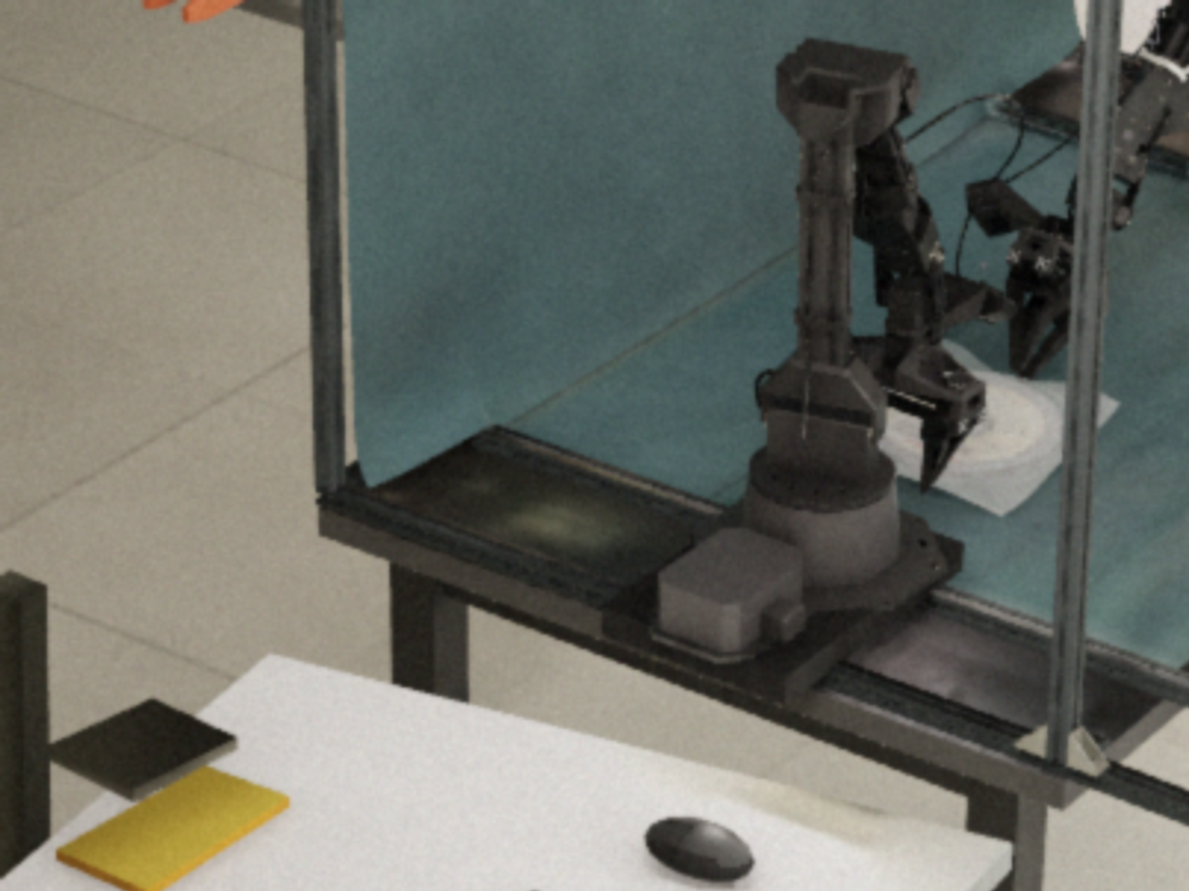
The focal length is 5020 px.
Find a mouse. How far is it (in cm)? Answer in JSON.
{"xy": [697, 842], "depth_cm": 388.5}
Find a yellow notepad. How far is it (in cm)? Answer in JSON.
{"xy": [228, 803], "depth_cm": 395.4}
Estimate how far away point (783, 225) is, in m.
4.806
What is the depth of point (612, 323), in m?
4.601
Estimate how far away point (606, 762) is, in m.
4.047
